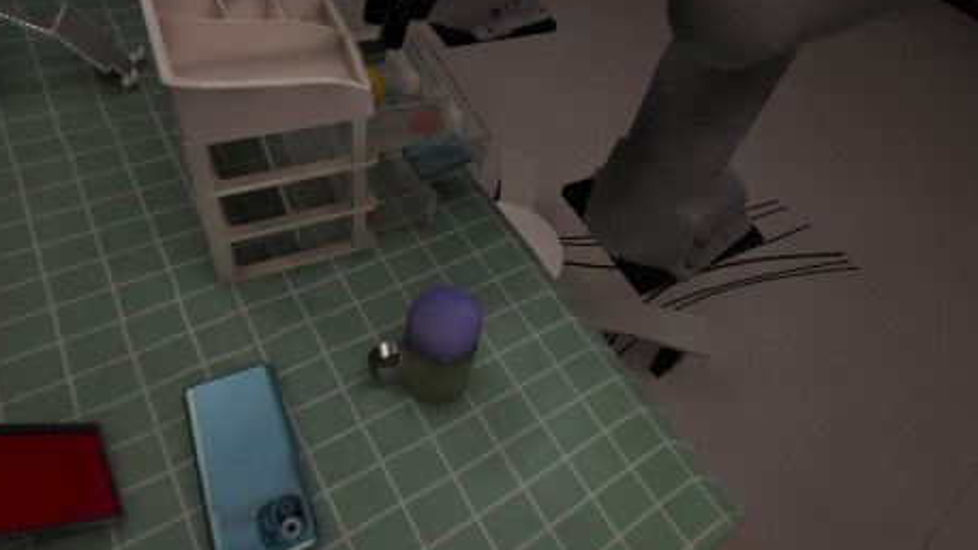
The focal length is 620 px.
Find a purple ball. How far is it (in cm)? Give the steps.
Position in the image: (441, 315)
Edges: (444, 285), (444, 361)
Apparent size = 361 - 285 = 76 px
Actual size ≈ 6.2 cm
Depth = focal length × actual size / apparent size = 620 × 6.2 / 76 = 50.6 cm
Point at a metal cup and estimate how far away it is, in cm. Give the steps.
Position in the image: (431, 388)
Edges: (365, 358), (472, 377)
Apparent size = √((472 - 365)² + (377 - 358)²) = 109 px
Actual size ≈ 9.8 cm
Depth = focal length × actual size / apparent size = 620 × 9.8 / 109 = 55.7 cm
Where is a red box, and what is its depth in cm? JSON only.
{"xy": [13, 491], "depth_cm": 41.1}
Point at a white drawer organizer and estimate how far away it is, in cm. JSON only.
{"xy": [317, 112], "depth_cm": 50.4}
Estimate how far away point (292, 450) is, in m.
0.505
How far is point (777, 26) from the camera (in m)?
0.434
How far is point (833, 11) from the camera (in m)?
0.442
